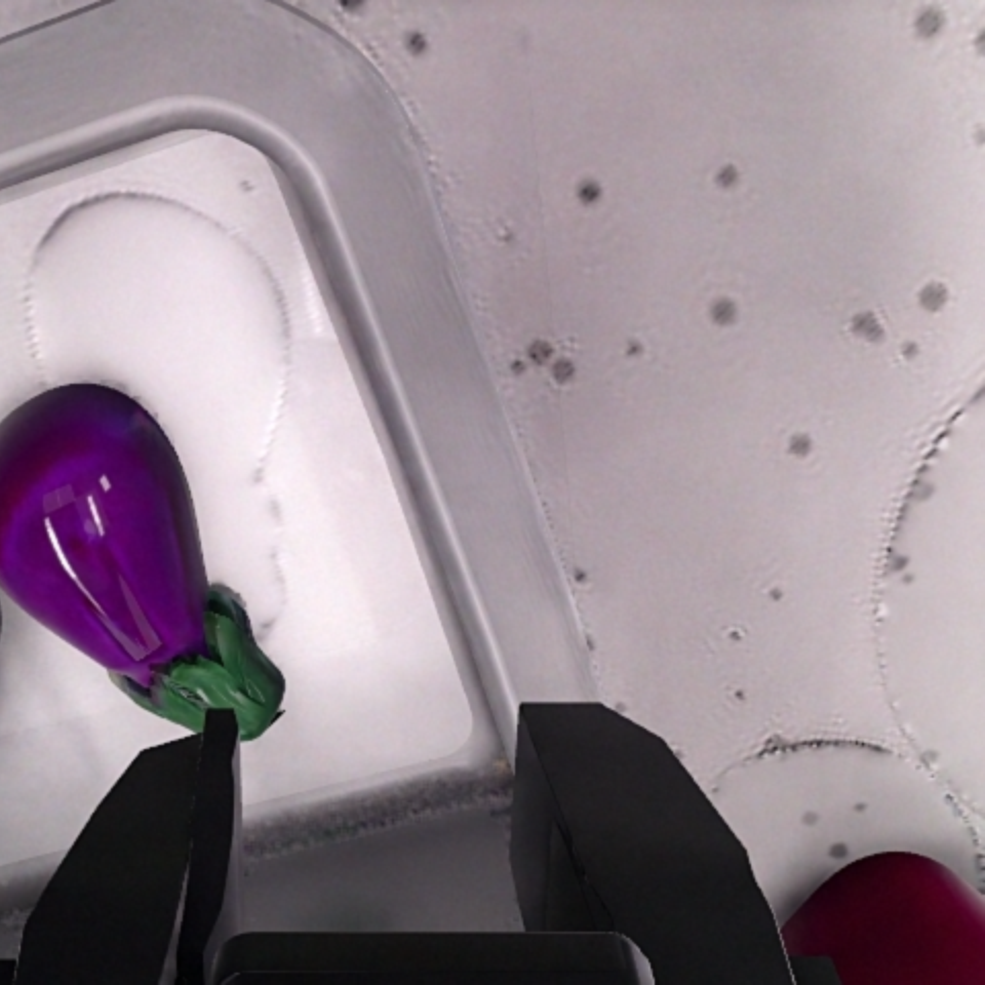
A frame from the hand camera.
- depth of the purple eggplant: 10 inches
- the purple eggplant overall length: 3 inches
